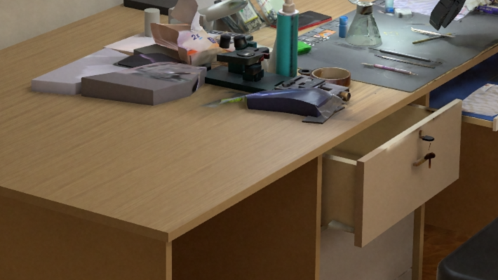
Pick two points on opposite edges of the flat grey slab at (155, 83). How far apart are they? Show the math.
True size ≈ 25.1 cm
Endpoints: (88, 97), (206, 73)
Size in pixels = √((206 − 88)² + (97 − 73)²) = 120 px
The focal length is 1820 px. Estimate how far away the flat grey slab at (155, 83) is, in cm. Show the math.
Depth = focal length × true size ÷ size in pixels = 1820 × 25.1 ÷ 120 = 380.7 cm
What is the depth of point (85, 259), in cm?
316.5
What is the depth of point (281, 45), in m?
3.79
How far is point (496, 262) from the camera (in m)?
3.85
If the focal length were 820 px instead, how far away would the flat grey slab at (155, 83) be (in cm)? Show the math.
Depth = focal length × true size ÷ size in pixels = 820 × 25.1 ÷ 120 = 171.5 cm
